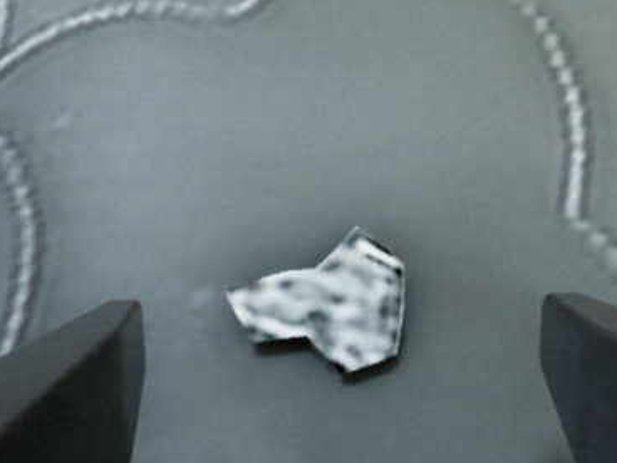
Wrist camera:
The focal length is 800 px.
<question>Tell me how far it is between point (230, 94) and the small crumpled scrap at (346, 319). In cm, please. No need to be exact.</question>
<answer>5 cm.</answer>
<question>Who's closer to the camera, point (309, 15) or point (332, 327)?</question>
<answer>Point (332, 327).</answer>
<question>Depth estimate for the small crumpled scrap at (346, 319), please. In cm, please. No need to be exact.</question>
<answer>14 cm.</answer>
<question>Guess how far point (230, 94) is from the lens. In cm, please. No need to be exact.</question>
<answer>16 cm.</answer>
<question>From where this photo was taken, how far away is point (262, 307), in cm? No need to be exact.</question>
<answer>15 cm.</answer>
<question>What's the distance between point (445, 279) and point (309, 15), in cm? No need to be exact.</question>
<answer>6 cm.</answer>
<question>Let me check the distance from point (416, 336) to point (393, 83). In cm, please. No need to be exact.</question>
<answer>5 cm.</answer>
